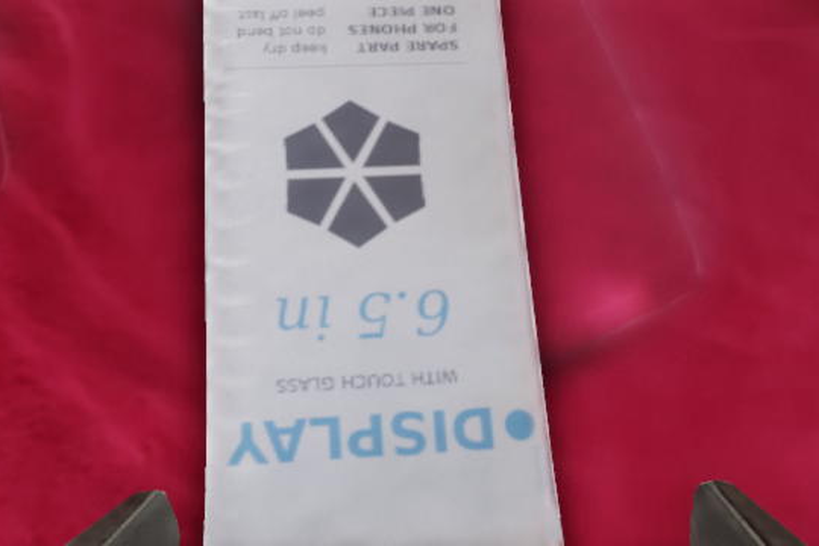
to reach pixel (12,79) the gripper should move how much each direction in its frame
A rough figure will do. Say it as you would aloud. Left twelve centimetres, up six centimetres and forward nine centimetres
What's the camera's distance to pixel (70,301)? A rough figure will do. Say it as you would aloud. Fourteen centimetres
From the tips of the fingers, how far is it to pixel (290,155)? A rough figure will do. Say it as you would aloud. Nine centimetres
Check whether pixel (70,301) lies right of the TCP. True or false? False
